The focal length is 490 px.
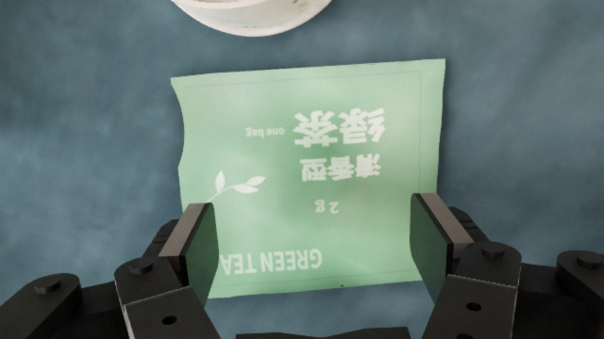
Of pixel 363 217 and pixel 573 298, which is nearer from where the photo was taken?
pixel 573 298

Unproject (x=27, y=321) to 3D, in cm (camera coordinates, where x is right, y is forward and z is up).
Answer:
(-5.2, 9.2, -2.9)

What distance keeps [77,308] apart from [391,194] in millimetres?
118

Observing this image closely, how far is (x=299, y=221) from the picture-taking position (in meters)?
0.19

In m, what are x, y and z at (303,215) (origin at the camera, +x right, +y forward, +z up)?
(0.001, 0.185, -0.017)

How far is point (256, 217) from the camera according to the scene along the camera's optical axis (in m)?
0.19

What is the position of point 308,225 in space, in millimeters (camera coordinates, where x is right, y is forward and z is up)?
(2, 187, -22)

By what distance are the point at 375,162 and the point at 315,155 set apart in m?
0.02

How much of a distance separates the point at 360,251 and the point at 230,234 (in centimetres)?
5.1

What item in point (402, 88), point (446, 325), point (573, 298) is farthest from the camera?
point (402, 88)

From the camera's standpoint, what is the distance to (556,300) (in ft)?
0.33

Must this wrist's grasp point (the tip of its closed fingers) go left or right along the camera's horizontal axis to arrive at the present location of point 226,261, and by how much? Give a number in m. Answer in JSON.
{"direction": "left", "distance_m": 0.033}

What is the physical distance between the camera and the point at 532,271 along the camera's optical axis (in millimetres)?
110

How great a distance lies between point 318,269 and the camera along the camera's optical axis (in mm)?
194

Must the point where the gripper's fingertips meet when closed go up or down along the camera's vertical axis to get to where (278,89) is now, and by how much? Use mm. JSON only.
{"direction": "up", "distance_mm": 47}

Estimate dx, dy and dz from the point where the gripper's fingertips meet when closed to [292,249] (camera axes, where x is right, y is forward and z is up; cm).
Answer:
(-0.7, 3.7, -1.3)

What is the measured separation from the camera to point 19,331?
8.9 centimetres

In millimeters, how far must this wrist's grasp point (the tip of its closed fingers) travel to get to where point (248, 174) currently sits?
40

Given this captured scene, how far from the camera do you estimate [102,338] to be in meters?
0.10

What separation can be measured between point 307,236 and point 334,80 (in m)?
0.06

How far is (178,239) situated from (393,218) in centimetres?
9.3

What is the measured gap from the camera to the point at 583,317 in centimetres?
10.0

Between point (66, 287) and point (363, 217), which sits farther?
point (363, 217)

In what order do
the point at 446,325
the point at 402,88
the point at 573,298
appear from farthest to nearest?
the point at 402,88 > the point at 573,298 > the point at 446,325

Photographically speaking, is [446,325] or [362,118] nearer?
[446,325]

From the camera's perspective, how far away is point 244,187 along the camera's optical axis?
0.601 feet

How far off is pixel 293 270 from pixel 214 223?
0.05m
